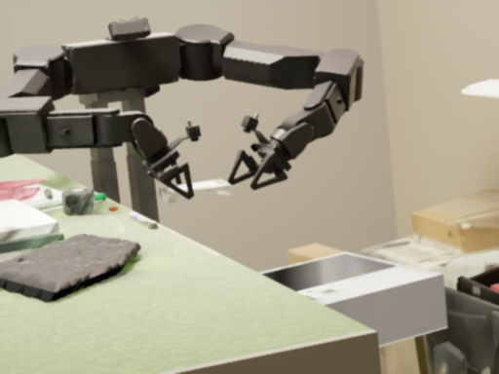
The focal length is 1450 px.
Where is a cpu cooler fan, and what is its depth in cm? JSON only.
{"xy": [72, 205], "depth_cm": 296.2}
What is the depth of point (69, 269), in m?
2.356
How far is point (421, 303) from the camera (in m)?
3.043
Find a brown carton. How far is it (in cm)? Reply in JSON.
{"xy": [437, 227], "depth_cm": 427.9}
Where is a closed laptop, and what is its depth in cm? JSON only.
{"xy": [19, 225], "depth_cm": 270.4}
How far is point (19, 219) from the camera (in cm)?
276.6
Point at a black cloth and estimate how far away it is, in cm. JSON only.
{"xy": [57, 274], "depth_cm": 232.8}
